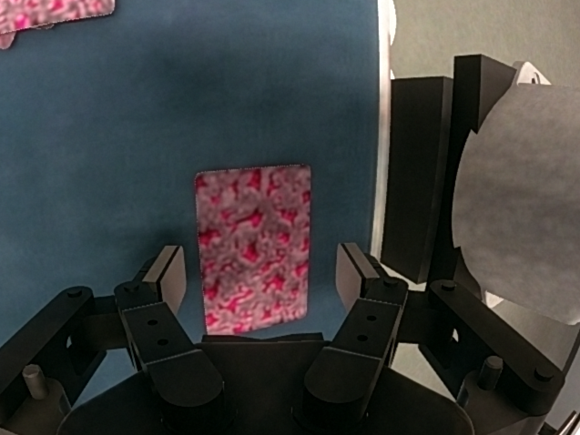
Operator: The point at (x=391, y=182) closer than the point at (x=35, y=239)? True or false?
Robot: False
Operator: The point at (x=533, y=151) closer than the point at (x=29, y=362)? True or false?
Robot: False
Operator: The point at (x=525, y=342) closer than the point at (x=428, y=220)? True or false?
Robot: True
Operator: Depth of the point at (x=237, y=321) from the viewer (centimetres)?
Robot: Approximately 18.1 cm
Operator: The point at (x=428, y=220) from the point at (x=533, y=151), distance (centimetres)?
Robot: Approximately 8.3 cm
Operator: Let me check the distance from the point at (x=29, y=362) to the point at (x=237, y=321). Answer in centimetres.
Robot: Approximately 12.2 cm
